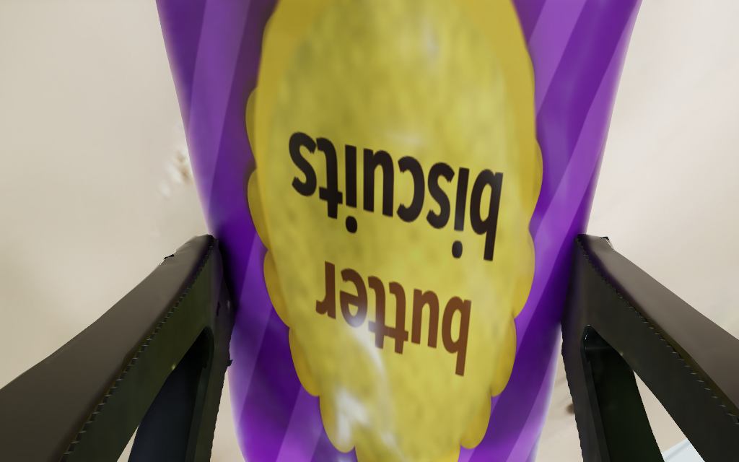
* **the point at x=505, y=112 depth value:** 8.4 centimetres
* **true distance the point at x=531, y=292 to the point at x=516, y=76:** 3.2 centimetres
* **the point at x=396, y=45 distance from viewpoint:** 7.9 centimetres
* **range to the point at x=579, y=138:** 8.8 centimetres
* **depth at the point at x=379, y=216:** 8.6 centimetres
